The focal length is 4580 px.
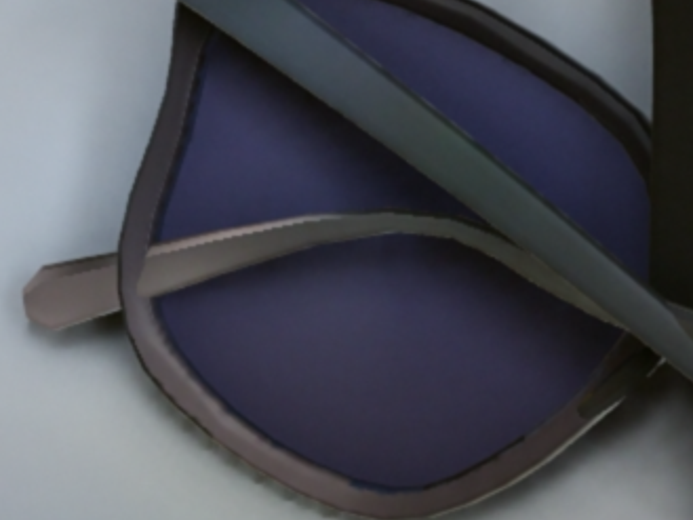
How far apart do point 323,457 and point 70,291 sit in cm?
3.5

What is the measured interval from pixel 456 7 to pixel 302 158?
2.5 centimetres

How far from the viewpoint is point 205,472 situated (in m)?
0.528

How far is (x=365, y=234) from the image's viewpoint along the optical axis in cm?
51.0

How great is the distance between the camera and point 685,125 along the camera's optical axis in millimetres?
491

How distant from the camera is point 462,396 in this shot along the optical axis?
518mm

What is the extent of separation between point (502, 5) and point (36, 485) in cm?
8.1

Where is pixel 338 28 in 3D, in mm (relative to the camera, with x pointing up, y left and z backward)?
(26, 1, -520)

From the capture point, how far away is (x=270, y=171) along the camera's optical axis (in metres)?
0.522

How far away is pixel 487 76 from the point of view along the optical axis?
51.7cm

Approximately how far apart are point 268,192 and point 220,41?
0.018 metres

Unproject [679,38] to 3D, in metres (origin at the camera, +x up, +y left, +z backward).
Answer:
(0.024, -0.035, -0.488)

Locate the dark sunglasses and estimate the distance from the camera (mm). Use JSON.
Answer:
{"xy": [434, 325], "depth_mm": 519}

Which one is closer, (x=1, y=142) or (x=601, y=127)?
(x=601, y=127)

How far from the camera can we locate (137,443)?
0.530 m

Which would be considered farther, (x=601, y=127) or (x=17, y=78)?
(x=17, y=78)

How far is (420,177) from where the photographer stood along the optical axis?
0.519 metres
